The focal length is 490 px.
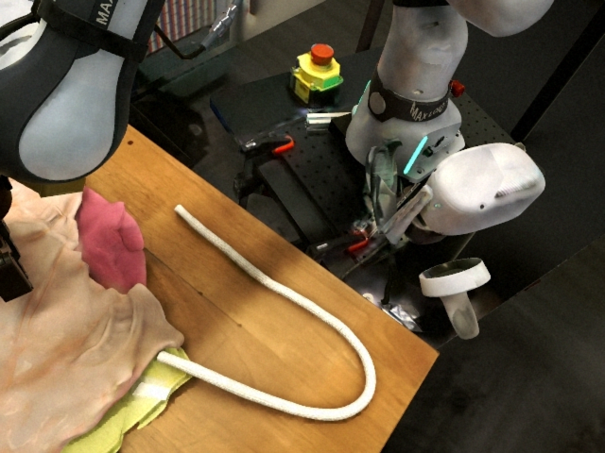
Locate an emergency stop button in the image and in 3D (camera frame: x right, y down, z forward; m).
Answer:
(319, 69), at (0.031, -0.296, 0.914)

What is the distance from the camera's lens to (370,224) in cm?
77.6

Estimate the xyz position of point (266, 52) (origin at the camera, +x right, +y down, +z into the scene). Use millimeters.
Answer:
(-175, -841, 2345)

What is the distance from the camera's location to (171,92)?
82.30 inches

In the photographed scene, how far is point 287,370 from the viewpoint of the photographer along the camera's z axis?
602mm

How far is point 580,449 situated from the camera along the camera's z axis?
150.5 cm

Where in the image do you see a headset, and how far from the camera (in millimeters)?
[498, 192], 594 millimeters

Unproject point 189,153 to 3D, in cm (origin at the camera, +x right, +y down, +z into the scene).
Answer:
(-44.6, -28.9, 191.9)

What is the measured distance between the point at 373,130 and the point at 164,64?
4.927 ft

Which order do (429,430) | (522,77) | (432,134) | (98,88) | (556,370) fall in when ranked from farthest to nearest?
(556,370) → (429,430) → (522,77) → (432,134) → (98,88)

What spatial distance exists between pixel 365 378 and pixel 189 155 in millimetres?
1481

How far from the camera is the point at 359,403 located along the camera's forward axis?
0.580 metres

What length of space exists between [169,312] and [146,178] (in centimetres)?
22.3

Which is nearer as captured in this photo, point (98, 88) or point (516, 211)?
point (98, 88)

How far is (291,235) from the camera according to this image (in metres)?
1.779

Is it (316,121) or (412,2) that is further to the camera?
(316,121)

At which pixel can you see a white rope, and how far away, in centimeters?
[285, 405], 55.8 centimeters

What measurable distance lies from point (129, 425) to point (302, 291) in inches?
10.42

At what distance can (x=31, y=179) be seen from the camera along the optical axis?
33.4 cm

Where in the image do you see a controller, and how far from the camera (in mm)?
[433, 280], 629 mm

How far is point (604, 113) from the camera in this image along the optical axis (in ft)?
3.671
